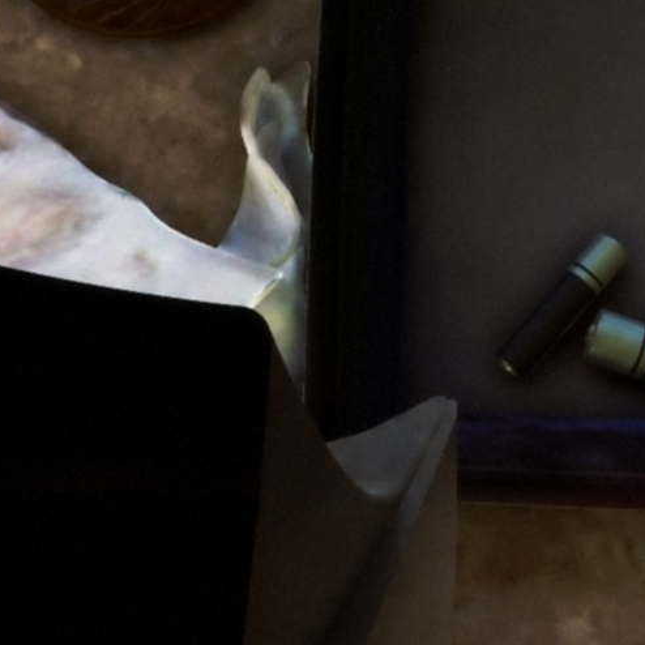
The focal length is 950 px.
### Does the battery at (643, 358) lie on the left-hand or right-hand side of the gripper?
right

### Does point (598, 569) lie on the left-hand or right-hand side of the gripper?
right

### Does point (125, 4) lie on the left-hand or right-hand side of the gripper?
left

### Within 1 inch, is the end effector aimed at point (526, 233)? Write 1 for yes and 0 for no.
0

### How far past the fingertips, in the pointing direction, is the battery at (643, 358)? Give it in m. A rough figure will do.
0.10 meters

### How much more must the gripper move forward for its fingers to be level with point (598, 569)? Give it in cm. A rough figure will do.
7 centimeters

